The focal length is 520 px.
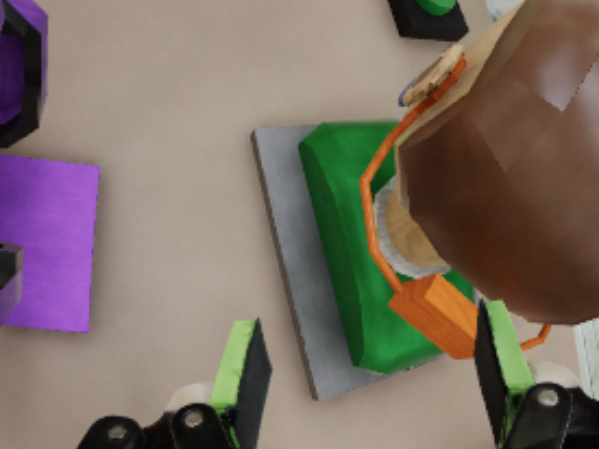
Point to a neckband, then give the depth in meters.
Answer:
(412, 304), 0.216 meters

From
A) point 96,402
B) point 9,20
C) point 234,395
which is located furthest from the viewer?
point 96,402

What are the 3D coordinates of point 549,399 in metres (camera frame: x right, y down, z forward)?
(0.054, 0.040, 0.101)

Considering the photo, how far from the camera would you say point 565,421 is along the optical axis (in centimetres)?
9.5

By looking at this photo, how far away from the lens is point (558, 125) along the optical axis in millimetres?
159

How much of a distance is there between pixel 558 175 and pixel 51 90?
1.088 feet

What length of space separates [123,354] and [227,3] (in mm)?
293

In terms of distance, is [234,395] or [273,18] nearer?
[234,395]

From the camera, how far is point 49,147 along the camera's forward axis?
12.93 inches

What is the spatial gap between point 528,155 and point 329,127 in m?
0.216

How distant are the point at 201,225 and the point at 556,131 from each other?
0.834 feet

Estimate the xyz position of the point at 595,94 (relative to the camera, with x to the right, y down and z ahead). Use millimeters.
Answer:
(104, -43, 157)

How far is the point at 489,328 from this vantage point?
0.129 m

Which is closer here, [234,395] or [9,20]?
[234,395]

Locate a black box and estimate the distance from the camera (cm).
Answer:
(428, 5), 45.7 cm

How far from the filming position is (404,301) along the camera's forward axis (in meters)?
0.220

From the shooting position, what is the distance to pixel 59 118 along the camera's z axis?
33.5cm

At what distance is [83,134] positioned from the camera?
0.340m

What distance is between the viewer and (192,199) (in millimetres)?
360
